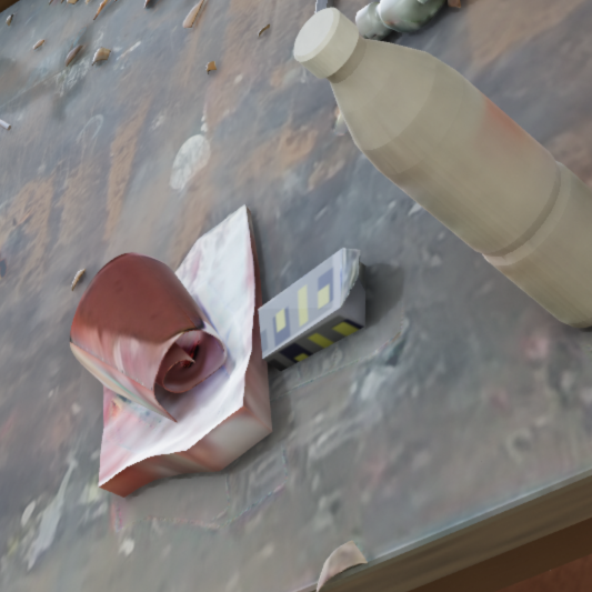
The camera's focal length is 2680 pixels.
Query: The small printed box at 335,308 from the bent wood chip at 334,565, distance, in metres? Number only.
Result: 0.17
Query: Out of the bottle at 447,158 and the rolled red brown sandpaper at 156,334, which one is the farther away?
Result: rolled red brown sandpaper
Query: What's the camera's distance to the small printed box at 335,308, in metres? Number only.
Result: 1.53
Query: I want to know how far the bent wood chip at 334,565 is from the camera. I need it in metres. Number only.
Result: 1.43
